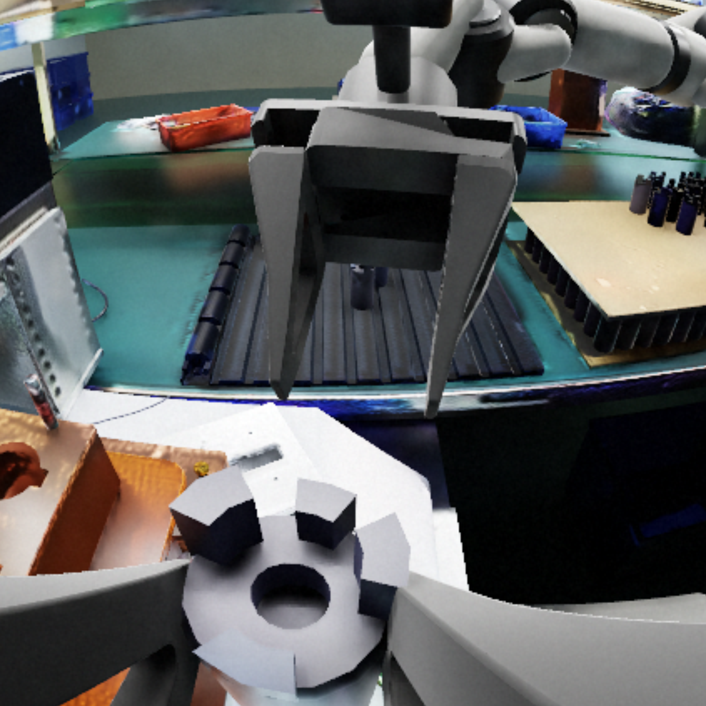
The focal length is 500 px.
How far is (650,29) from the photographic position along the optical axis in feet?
0.856

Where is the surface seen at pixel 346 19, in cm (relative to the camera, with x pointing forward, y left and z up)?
(13.2, 0.1, 10.3)

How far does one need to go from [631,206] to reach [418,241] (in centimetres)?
65.0

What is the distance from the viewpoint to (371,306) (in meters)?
0.591

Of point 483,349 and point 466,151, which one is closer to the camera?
point 466,151

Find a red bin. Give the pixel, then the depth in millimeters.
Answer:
(182, 129), 1099 millimeters

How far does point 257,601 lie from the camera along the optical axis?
0.214 feet

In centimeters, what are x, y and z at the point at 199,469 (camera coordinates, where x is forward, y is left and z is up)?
(21.9, 6.8, -5.5)

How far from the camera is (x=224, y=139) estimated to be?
117.7 centimetres

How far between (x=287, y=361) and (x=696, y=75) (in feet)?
1.292

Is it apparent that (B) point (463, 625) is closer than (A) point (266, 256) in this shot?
Yes

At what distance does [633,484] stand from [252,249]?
1.196 metres

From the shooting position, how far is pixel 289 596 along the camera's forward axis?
0.067m

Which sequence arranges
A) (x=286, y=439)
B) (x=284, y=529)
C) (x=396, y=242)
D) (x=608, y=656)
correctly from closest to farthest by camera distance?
1. (x=608, y=656)
2. (x=284, y=529)
3. (x=396, y=242)
4. (x=286, y=439)

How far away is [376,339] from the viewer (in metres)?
0.554

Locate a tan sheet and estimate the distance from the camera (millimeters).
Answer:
[584, 239], 604 millimeters

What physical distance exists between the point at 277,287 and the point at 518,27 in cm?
20.0

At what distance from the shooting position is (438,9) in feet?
0.400

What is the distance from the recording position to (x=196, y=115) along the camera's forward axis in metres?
1.224
